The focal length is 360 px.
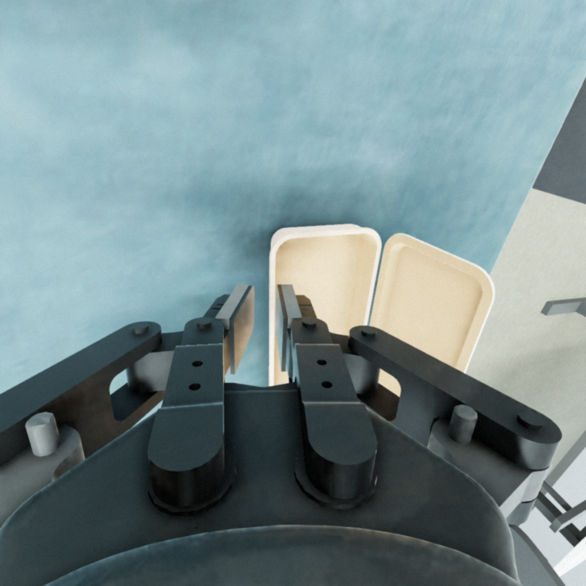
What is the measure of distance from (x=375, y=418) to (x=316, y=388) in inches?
0.59

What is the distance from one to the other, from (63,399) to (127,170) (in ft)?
0.269

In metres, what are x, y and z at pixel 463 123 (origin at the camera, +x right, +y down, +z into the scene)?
(0.083, -0.082, 0.174)

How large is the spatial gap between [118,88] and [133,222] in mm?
45

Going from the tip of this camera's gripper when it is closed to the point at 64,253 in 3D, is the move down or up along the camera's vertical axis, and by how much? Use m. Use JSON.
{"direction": "up", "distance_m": 0.022}

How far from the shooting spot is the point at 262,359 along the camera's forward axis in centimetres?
20.0

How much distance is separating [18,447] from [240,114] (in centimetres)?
12.0

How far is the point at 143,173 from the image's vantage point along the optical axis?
12.9cm

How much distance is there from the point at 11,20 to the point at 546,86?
8.88 inches

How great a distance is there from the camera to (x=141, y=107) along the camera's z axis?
119 millimetres

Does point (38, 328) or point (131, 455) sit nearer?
point (131, 455)

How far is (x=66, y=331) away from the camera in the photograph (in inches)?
5.81

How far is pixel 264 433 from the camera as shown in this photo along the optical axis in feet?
0.240

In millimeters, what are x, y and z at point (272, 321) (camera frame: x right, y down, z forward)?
(-10, 13, 165)

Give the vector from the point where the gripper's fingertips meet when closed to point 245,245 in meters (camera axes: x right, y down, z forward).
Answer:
(-0.008, -0.029, 0.006)

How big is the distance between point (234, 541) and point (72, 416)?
0.243 feet

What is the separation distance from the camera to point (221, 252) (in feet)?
0.516

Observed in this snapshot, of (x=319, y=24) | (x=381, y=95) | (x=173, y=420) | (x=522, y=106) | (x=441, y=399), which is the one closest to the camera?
(x=173, y=420)

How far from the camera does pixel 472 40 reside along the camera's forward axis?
0.154m

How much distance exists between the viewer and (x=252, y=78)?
12.8 centimetres

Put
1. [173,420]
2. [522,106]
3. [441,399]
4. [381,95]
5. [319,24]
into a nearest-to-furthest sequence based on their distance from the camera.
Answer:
[173,420] < [441,399] < [319,24] < [381,95] < [522,106]

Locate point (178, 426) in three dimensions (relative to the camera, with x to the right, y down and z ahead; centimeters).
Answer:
(-2.0, 2.3, 6.2)

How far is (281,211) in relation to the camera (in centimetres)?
15.9

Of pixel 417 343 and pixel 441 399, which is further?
pixel 417 343

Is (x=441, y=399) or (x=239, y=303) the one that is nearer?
(x=441, y=399)

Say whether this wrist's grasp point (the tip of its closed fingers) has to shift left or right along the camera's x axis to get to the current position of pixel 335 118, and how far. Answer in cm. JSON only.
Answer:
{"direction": "right", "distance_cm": 3.1}

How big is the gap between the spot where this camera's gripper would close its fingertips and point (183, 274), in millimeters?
38
